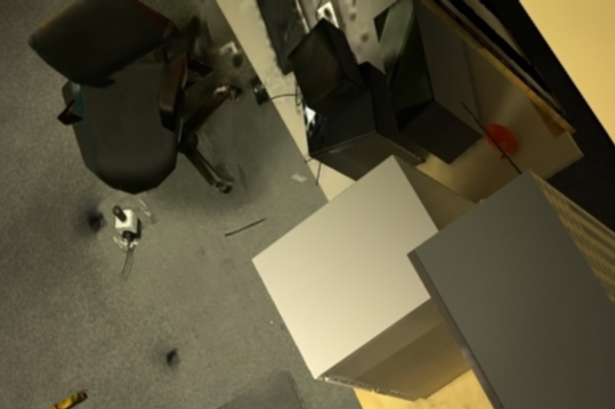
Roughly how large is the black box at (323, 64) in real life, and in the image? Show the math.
Real span: about 25.1 cm
Opposite edges: (310, 31), (341, 110)
Span in pixels = sqrt((341 - 310)^2 + (110 - 31)^2) = 85 px
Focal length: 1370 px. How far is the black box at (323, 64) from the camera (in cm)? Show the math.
Depth = focal length * real span / span in pixels = 1370 * 25.1 / 85 = 404.6 cm
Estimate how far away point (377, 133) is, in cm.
403.2
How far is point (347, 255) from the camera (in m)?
3.48
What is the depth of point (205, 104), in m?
5.51
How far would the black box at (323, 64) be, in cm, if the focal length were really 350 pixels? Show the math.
Depth = focal length * real span / span in pixels = 350 * 25.1 / 85 = 103.4 cm
